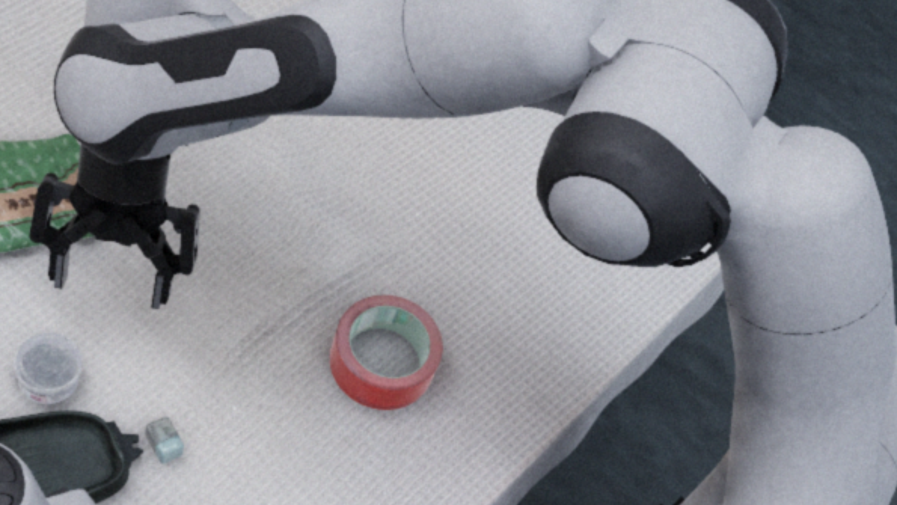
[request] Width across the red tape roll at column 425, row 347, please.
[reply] 10 cm
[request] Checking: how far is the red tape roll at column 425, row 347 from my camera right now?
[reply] 139 cm
